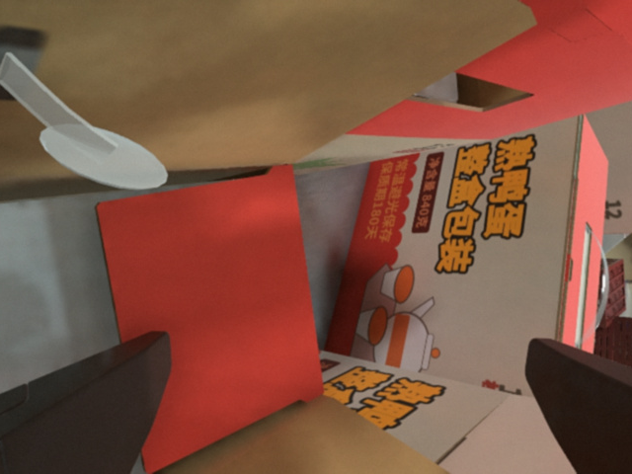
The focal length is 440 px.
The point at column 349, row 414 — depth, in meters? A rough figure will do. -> It's 0.15 m away.
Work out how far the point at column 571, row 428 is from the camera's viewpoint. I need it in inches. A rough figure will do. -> About 4 in from the camera.
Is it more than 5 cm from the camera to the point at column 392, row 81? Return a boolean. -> true
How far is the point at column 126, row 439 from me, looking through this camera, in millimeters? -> About 83 mm from the camera.
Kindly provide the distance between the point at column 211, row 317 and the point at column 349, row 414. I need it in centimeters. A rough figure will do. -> Around 6 cm.
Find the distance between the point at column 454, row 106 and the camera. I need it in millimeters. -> That's 153 mm.
